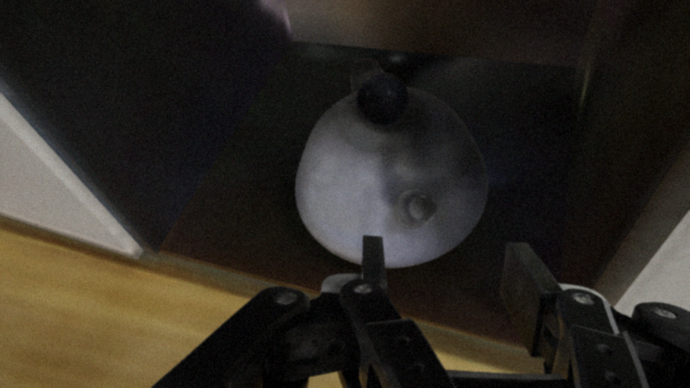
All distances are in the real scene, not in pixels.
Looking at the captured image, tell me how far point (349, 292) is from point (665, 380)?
0.080 meters

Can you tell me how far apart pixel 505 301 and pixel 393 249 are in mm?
121

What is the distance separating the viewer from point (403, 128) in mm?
273

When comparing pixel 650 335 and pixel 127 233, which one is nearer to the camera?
pixel 650 335

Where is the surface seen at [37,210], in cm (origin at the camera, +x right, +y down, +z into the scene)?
(-23.0, 1.2, 34.7)

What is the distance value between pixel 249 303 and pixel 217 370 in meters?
0.025

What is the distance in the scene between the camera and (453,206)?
0.277 meters

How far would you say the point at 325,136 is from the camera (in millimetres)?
288

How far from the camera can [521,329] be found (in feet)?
0.469

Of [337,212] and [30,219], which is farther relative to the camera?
[30,219]

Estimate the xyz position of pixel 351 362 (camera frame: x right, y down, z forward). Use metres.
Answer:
(0.002, 0.044, 0.121)

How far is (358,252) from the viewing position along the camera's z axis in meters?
0.287

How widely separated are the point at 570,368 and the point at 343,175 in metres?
0.186

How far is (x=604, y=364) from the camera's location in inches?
3.44

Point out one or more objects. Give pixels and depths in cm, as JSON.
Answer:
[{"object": "grey kettle", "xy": [401, 196], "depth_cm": 26.1}, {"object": "light grey panel", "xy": [63, 203], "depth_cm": 31.1}]

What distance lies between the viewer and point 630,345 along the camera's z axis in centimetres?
9.4

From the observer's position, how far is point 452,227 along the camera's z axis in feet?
0.925

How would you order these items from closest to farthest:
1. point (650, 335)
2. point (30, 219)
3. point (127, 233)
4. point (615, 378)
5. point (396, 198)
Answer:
point (615, 378) → point (650, 335) → point (396, 198) → point (127, 233) → point (30, 219)
